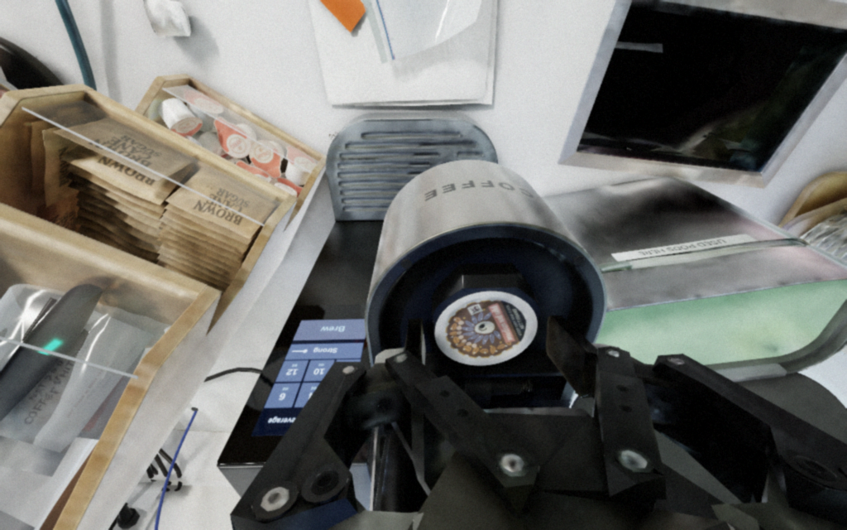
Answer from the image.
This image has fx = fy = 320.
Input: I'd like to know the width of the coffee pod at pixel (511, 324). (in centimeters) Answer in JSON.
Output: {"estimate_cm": 5.0}
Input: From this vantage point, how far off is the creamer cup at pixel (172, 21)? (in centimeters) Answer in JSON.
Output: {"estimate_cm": 30.1}
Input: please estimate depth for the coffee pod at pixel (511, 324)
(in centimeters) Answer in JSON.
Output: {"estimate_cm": 15.7}
